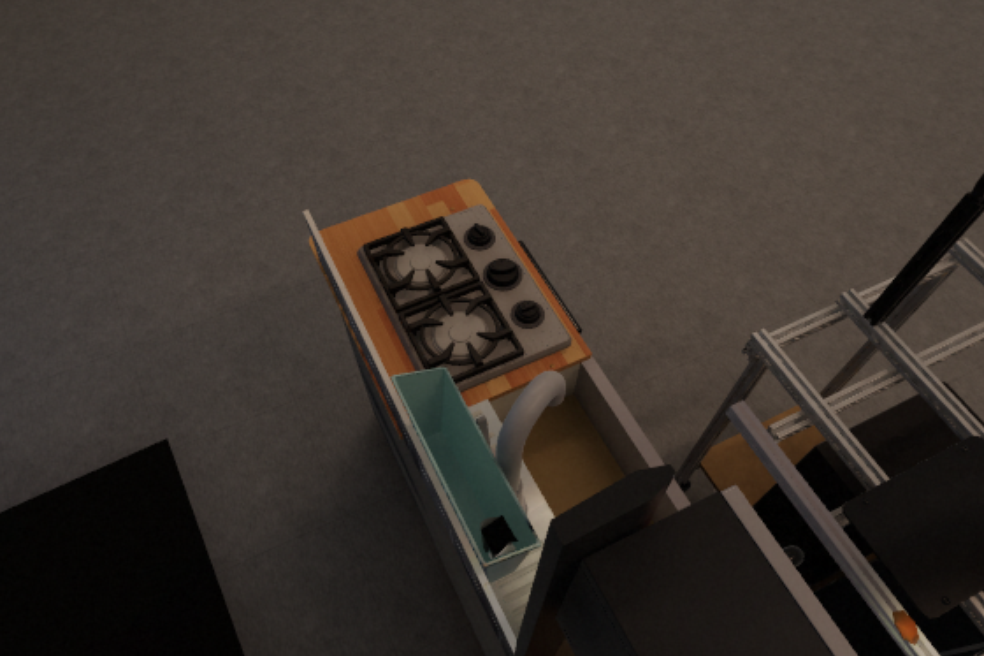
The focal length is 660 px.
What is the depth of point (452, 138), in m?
1.882
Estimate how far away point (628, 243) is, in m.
1.694
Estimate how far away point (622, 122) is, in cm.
190.9
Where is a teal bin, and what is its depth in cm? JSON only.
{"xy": [468, 466], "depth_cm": 74.8}
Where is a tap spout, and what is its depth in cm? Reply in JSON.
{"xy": [522, 408], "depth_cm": 61.2}
